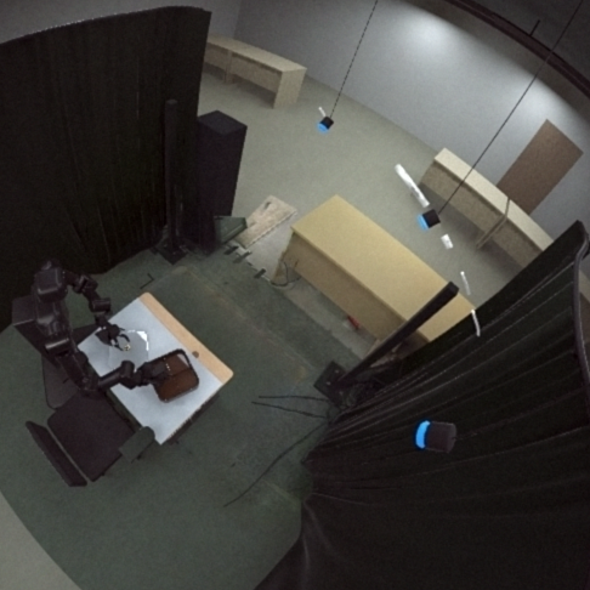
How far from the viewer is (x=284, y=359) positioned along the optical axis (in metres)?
2.635

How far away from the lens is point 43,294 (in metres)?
1.140

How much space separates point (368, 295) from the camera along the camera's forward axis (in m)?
2.391

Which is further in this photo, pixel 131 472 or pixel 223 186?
pixel 223 186

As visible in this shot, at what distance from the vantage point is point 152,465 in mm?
1914

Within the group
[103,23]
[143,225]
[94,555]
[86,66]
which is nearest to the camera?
[103,23]

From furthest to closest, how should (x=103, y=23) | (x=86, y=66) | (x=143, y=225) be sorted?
1. (x=143, y=225)
2. (x=86, y=66)
3. (x=103, y=23)

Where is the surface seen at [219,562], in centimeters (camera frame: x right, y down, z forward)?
(-52.3, 184.5, 165.3)

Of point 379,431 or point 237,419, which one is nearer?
point 379,431

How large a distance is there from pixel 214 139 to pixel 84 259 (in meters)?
1.477

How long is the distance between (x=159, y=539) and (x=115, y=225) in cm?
240.6

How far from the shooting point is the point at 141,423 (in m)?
1.558

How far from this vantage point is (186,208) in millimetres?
2661

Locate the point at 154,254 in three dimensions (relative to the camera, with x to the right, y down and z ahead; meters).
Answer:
(-1.321, -0.383, 2.841)

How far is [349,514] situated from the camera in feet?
4.519

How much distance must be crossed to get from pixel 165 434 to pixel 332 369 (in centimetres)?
151.9

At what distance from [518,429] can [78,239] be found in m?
2.787

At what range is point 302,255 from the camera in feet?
8.516

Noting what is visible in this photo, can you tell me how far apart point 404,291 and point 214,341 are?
1553mm

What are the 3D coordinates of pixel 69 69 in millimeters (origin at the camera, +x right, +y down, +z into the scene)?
(-1217, -1217, 1145)

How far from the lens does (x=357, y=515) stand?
1297mm

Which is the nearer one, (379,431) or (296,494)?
(379,431)

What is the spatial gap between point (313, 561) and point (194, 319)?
2.007 meters
